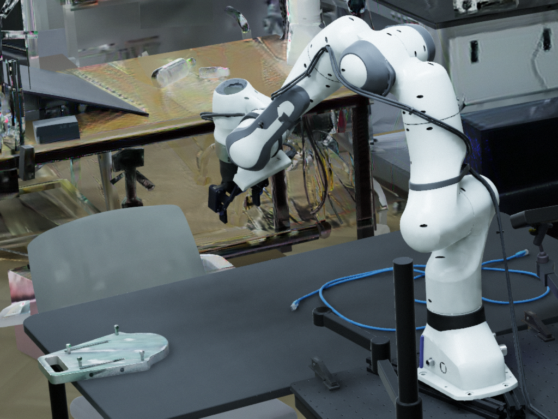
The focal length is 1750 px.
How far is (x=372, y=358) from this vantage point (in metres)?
3.312

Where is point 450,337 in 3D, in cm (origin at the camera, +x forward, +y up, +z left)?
(344.6, -25.3, -33.7)

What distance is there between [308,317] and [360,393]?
469 millimetres

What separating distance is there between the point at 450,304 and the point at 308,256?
93.6cm

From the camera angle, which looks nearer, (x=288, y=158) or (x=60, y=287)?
(x=288, y=158)

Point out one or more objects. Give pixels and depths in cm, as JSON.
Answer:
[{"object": "blue cord", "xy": [324, 287], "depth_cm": 410.5}, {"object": "pale board", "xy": [94, 359], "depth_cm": 377.4}]

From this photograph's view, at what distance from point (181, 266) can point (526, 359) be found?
121.4cm

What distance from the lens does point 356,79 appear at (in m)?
3.348

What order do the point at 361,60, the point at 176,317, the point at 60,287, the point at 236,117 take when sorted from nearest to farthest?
the point at 361,60
the point at 236,117
the point at 176,317
the point at 60,287

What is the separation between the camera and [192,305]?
13.388ft

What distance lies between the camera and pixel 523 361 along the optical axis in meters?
3.622

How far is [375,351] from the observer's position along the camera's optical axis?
330.0 cm

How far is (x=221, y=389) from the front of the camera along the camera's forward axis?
363.5 cm

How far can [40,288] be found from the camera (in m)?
4.369

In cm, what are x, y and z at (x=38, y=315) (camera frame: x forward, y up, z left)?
(408.7, -24.6, 56.0)

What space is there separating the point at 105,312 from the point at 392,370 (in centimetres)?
102.4

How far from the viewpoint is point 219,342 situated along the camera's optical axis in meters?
3.869

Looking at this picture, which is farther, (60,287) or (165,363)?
(60,287)
